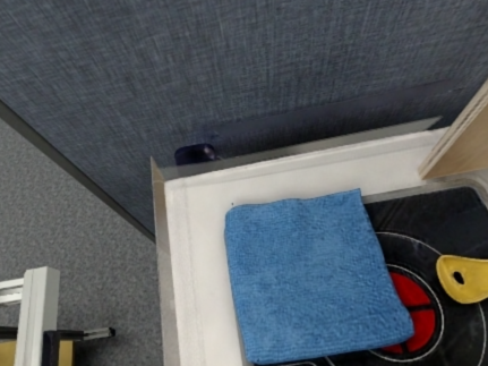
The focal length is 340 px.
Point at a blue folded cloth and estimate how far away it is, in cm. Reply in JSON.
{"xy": [288, 309], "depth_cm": 23.0}
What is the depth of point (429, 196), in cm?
25.1
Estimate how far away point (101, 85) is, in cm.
29.9
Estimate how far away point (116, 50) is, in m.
0.267
